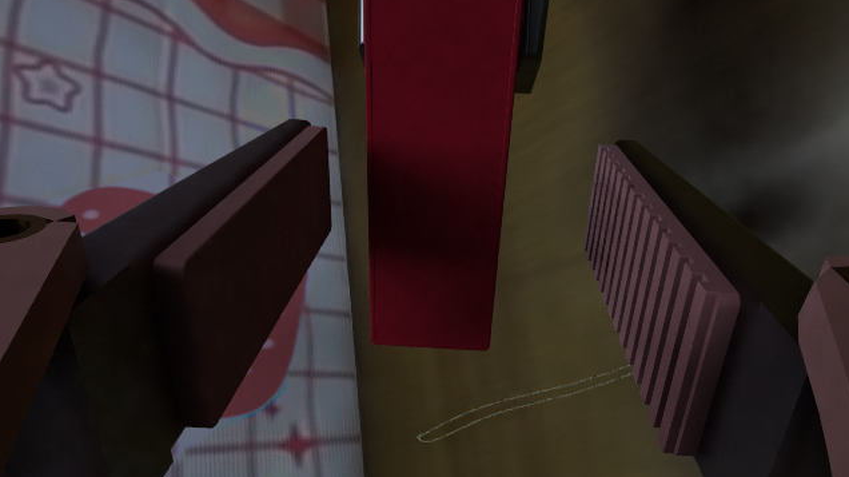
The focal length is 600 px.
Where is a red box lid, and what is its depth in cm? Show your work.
Location: (421, 70)
Edges: (365, 123), (511, 123)
Size in pixels = 511 - 365 = 146 px
True size ≈ 2.4 cm
Depth = focal length · true size / size in pixels = 600 · 2.4 / 146 = 9.9 cm
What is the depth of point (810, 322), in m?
0.043
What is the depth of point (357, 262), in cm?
40.5
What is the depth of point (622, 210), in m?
0.086
